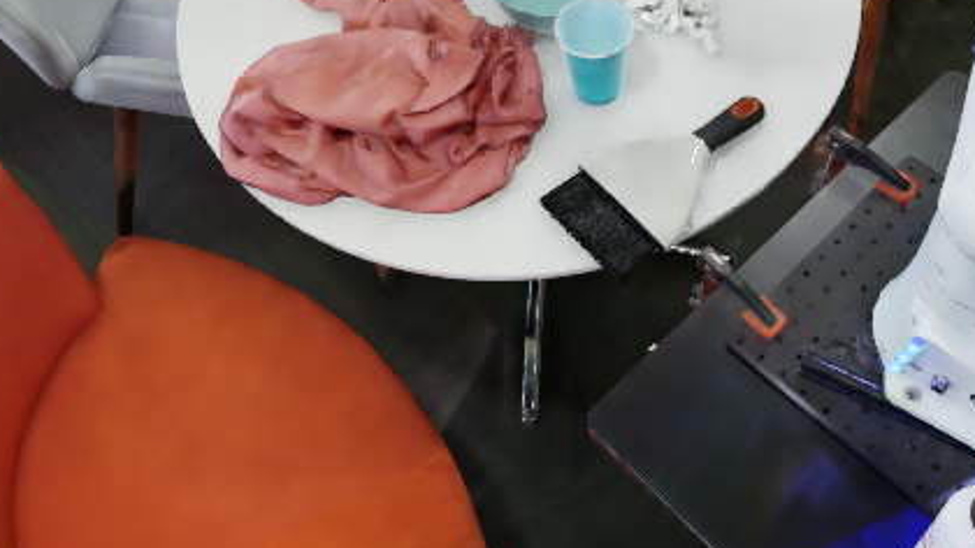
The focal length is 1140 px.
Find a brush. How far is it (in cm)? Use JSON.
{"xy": [616, 210], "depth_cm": 129.0}
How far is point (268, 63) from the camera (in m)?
1.392
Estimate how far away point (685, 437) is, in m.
1.066
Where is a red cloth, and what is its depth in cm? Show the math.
Pixel: (407, 96)
Edges: (288, 43), (533, 139)
Size in pixels = √((533 - 288)² + (139 - 43)²) = 263 px
Real size ≈ 32.5 cm
Distance = focal length × real size / size in pixels = 1140 × 32.5 / 263 = 140.9 cm
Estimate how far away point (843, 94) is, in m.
2.295
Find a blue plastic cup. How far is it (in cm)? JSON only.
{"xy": [593, 70], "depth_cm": 133.0}
